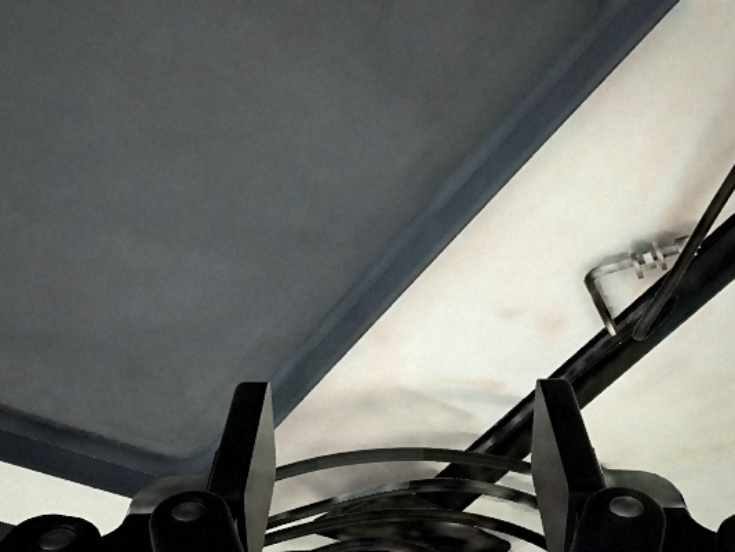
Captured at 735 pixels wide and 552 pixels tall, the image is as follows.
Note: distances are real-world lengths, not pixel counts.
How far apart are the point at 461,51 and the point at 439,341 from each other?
164 mm

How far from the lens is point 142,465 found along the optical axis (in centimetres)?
52.1

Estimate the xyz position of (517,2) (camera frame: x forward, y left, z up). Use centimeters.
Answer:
(35.9, -5.5, 10.0)

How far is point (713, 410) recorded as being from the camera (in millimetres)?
513

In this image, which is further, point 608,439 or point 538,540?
point 538,540

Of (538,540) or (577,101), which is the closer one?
(577,101)

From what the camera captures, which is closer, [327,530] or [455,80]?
[455,80]

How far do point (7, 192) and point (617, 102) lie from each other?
0.247 metres

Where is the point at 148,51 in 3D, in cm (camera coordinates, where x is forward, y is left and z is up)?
(35.7, 7.9, 8.1)

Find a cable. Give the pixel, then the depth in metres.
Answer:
[483, 458], 0.503 metres

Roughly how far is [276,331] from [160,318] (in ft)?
0.177

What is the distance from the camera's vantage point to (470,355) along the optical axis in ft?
1.626

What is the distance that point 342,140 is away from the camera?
39.0cm

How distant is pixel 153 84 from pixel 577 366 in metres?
0.258

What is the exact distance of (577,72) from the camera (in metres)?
0.361

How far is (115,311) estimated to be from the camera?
1.475 feet

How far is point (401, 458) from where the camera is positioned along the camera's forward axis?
1.630 ft

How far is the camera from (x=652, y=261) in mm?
442
